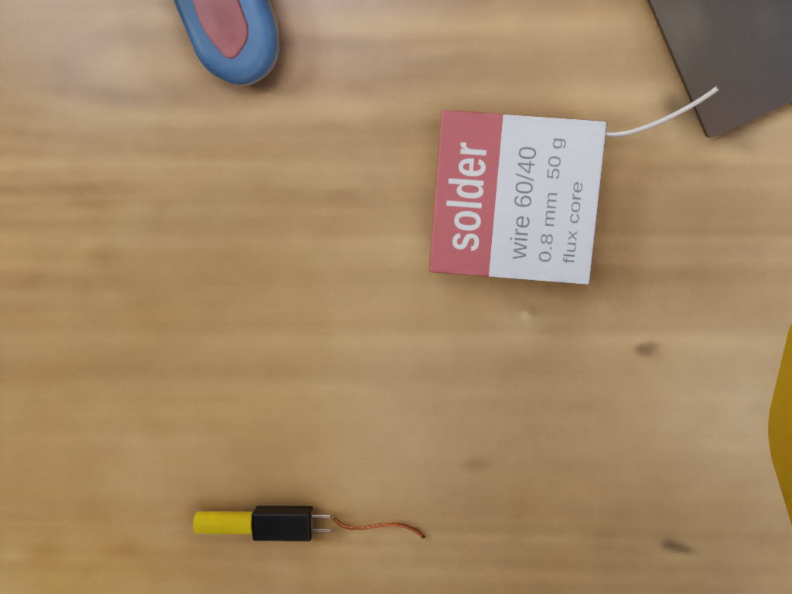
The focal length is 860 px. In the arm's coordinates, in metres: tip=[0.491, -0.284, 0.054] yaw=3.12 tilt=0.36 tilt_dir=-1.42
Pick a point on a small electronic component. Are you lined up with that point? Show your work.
Small electronic component: pixel (209, 524)
Spot straight below the gripper: (385, 223)
Offset right in the picture ≈ -0.047 m
Offset up in the picture ≈ -0.081 m
Picture right, in the arm's axes = (cos(yaw), sin(yaw)) = (cos(3.12), sin(3.12)) = (-1.000, 0.022)
Picture up, in the arm's axes = (-sin(yaw), cos(yaw)) = (-0.022, -1.000)
Move = offset right * picture right + offset up * picture up = -0.047 * (-1.000, 0.022) + (-0.081) * (-0.022, -1.000) = (0.049, 0.080) m
New position = tip + move = (0.491, -0.284) + (0.049, 0.080) = (0.540, -0.204) m
Distance to move = sqrt(0.049^2 + 0.080^2) = 0.094 m
Lined up (within 0.02 m)? 0.094 >= 0.02, so no
